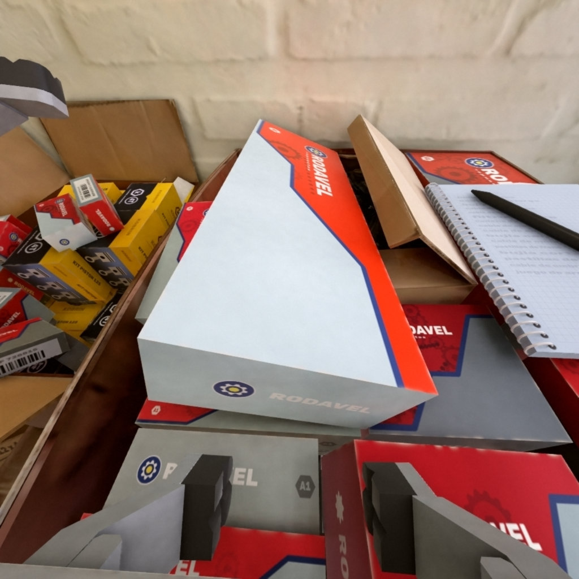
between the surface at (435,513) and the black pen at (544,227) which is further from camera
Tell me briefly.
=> the black pen at (544,227)
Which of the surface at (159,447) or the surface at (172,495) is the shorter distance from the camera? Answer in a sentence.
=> I'd say the surface at (172,495).
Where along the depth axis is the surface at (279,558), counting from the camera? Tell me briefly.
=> Around 102 mm.
